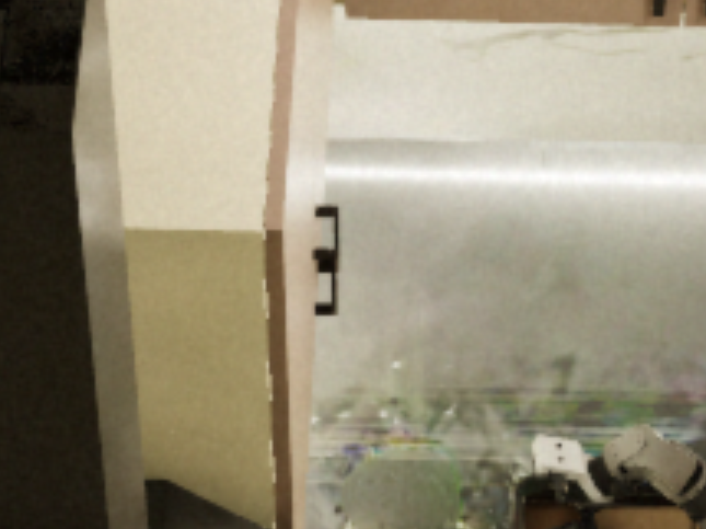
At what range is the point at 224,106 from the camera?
401.6 centimetres

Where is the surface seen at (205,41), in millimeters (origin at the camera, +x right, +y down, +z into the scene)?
(-141, -213, 4069)

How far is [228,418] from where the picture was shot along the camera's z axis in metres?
4.14

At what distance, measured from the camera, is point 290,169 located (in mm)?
4028

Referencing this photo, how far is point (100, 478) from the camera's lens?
3482mm

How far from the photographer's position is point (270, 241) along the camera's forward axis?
3933mm

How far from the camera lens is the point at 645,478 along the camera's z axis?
16.288 ft

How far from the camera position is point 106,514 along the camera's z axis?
11.551ft

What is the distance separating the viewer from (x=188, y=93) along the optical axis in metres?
4.03

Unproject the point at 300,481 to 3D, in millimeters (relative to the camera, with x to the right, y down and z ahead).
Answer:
(-54, 224, 4408)

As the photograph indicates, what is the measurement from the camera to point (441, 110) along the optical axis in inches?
220.89
